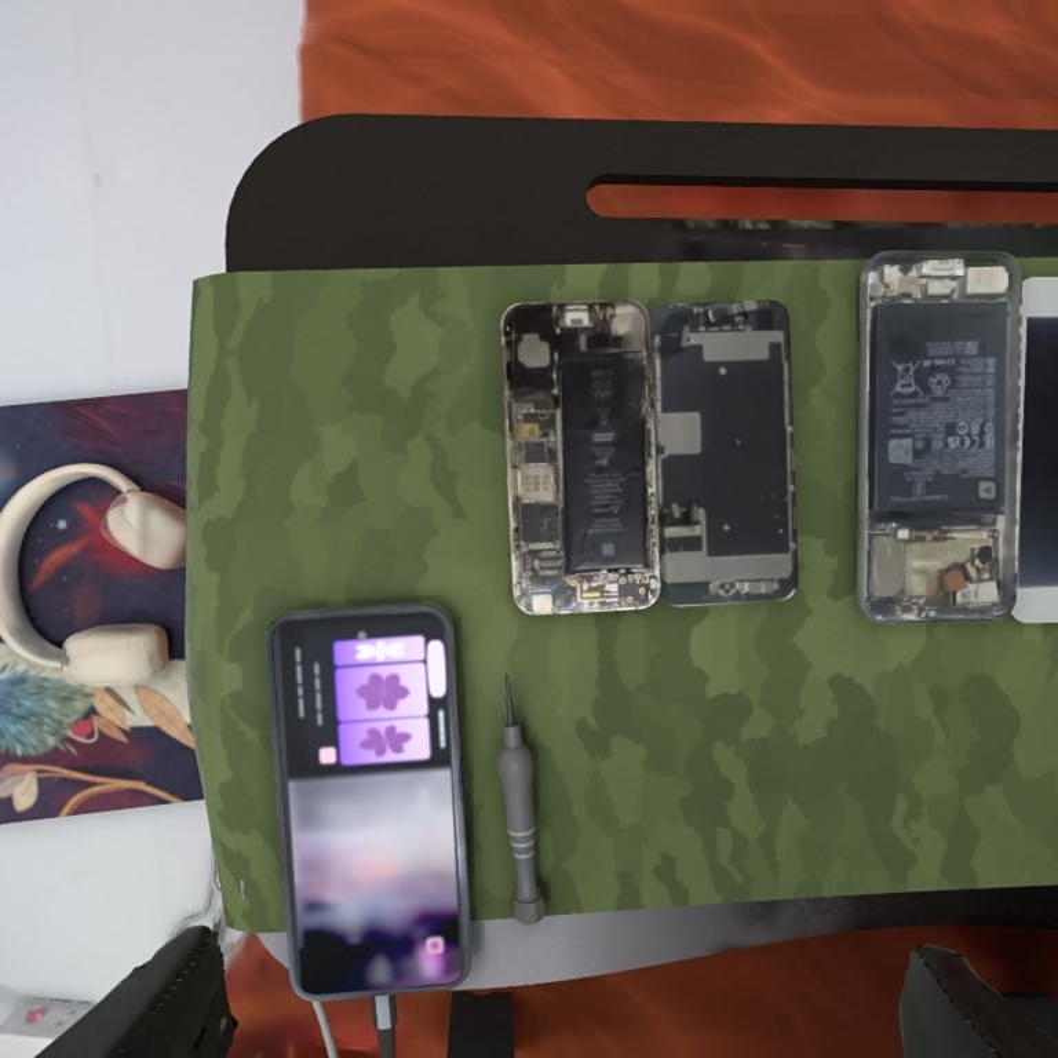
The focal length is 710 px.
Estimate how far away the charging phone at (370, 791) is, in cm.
31.7
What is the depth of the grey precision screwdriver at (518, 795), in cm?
31.5
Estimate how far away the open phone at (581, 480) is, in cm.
31.5
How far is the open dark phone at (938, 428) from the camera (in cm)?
32.3
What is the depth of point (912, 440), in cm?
31.8
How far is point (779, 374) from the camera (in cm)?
31.9
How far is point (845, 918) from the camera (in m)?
0.339
